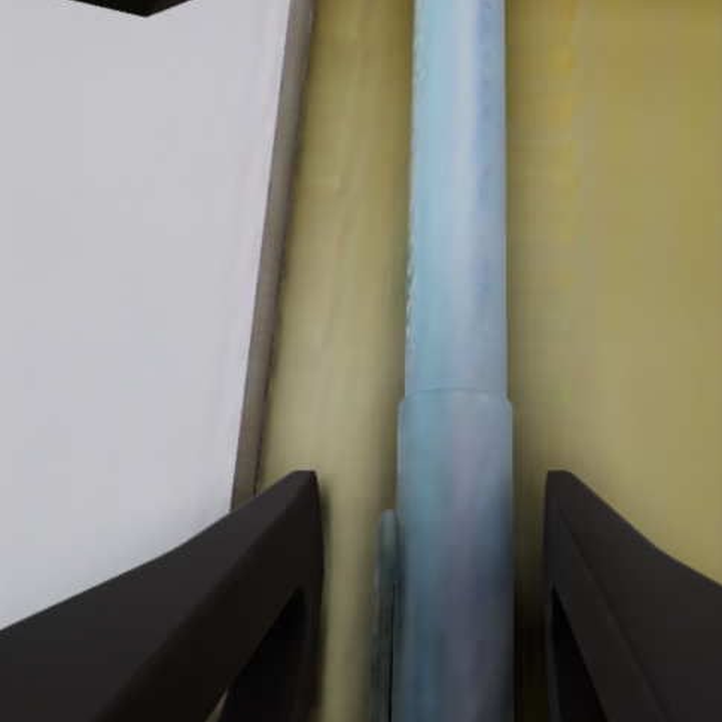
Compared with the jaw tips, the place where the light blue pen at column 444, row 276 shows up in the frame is higher.
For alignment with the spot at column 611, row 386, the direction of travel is right.
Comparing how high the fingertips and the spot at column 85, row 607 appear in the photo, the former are higher.
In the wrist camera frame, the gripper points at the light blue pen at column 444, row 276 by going up.
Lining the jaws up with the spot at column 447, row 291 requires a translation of 0 inches right and 1 inch up.
